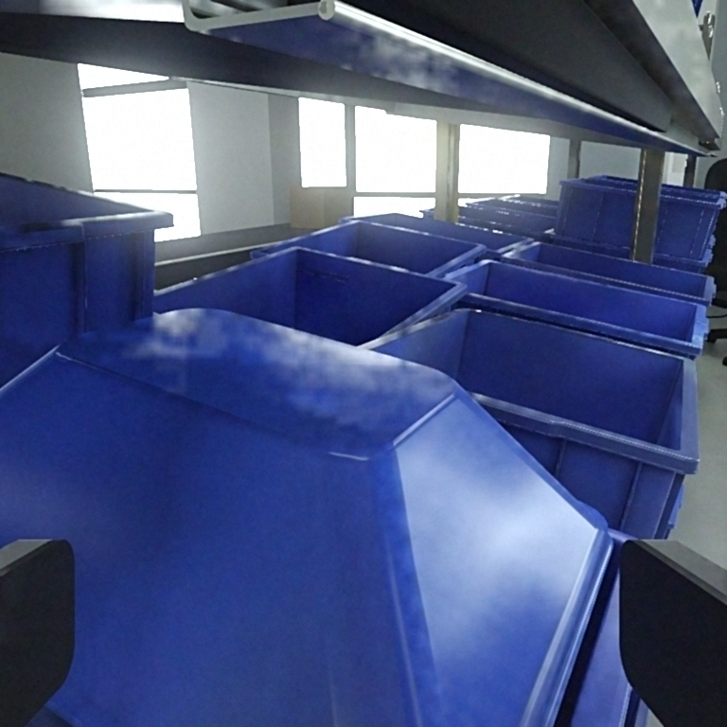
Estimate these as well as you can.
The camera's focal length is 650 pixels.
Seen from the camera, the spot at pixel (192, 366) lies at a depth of 382 mm.
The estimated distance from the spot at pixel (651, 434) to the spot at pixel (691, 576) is 1007 mm.
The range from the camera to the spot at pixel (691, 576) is 81 mm.
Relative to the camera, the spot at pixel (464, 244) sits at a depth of 1604 mm.
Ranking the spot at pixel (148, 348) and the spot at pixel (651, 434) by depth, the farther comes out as the spot at pixel (651, 434).
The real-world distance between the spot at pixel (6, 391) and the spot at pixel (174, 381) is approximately 110 mm.
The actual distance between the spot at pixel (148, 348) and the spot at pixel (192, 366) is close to 40 mm.
